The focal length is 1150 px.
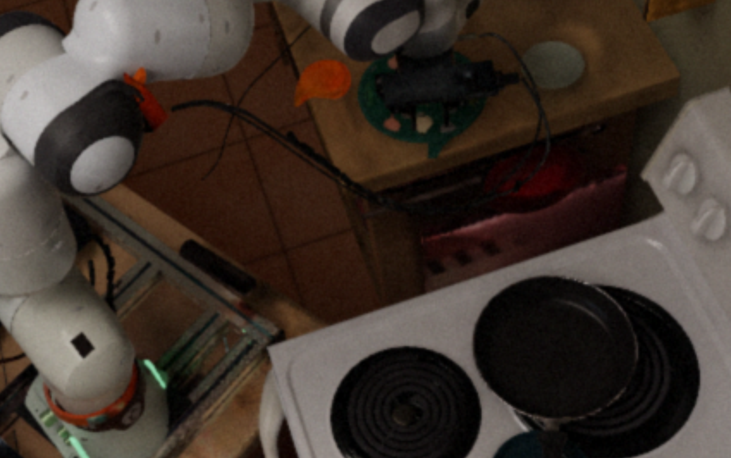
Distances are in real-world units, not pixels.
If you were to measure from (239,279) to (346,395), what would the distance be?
331 mm

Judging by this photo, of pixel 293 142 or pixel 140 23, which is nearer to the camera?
pixel 140 23

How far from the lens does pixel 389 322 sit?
5.091 ft

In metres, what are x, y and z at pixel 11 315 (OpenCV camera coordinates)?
(-0.411, 0.101, 1.327)

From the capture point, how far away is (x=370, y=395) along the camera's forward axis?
1.484 meters

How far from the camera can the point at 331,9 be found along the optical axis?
4.326 ft

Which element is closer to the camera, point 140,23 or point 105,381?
point 140,23

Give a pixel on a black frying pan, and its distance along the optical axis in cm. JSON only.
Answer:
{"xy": [559, 371], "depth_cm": 147.6}

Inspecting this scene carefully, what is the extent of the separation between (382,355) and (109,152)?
0.572 m

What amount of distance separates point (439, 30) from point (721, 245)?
1.382 feet

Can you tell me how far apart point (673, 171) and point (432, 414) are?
0.421 m

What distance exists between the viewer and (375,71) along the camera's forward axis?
178.8 cm

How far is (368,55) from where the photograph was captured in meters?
1.332

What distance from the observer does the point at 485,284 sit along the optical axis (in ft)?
5.134

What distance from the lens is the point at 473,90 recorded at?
140.8 cm

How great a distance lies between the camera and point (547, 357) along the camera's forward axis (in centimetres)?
148.8

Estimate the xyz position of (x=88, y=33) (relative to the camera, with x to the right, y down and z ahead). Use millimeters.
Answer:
(-264, -186, 1094)
